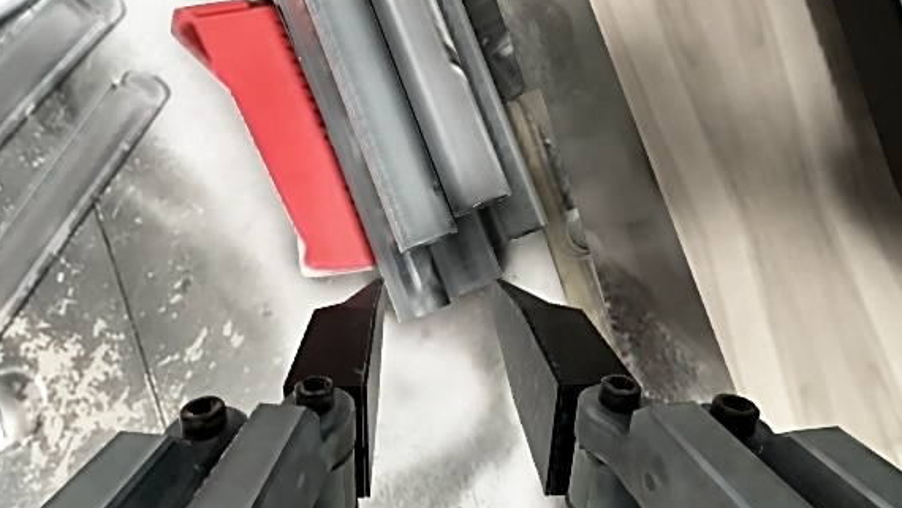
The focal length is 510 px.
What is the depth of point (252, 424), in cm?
5.1
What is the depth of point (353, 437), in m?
0.067
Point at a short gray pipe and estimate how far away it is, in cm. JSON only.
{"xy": [480, 163], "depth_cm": 17.3}
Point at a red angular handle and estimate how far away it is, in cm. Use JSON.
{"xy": [328, 233], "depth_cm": 19.2}
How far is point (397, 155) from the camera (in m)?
0.173
